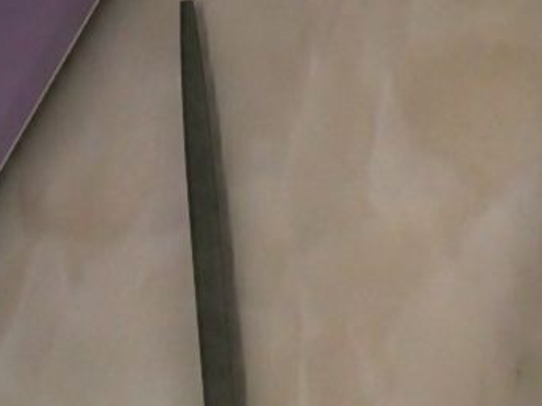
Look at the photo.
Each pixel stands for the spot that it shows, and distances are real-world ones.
How much distance lies between point (30, 114) and point (310, 131), point to point? A rough figure will do. Answer in a sentence.
Answer:
My estimate is 5 centimetres.
What's the z-distance of point (310, 131) from the camera? A rough figure will do. Answer in a sentence.
Answer:
It's about 20 centimetres away.
Which would the camera see as farther away: point (27, 142) or point (420, 38)? Tell me briefly.
Answer:
Farther: point (27, 142)
Can you tell how far point (310, 375) is from the camera? A rough figure will do. Tell me briefly.
Answer:
About 20 centimetres.
how far away is point (199, 333) from the camera in this shot
A rough figure will do. Tell me briefly.
Answer:
20 centimetres.
Find the real distance, not the image one, between point (199, 333) and point (420, 38). A rough figure will do. Tell me briefly.
Answer:
Best guess: 6 centimetres.
